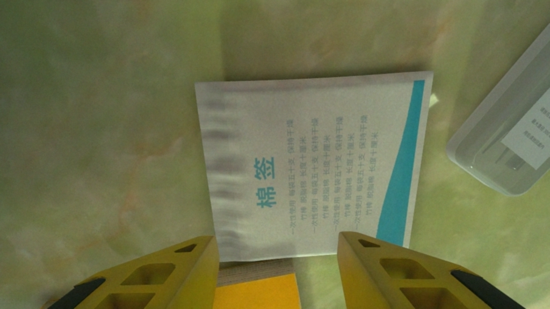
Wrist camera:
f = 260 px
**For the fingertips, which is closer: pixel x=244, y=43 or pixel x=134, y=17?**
pixel x=244, y=43

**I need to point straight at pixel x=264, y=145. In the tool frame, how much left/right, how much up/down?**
left by 0.6 centimetres / up by 2.3 centimetres

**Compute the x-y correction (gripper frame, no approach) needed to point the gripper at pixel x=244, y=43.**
left by 1.4 centimetres / up by 6.4 centimetres

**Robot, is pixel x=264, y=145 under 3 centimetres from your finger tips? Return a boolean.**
false

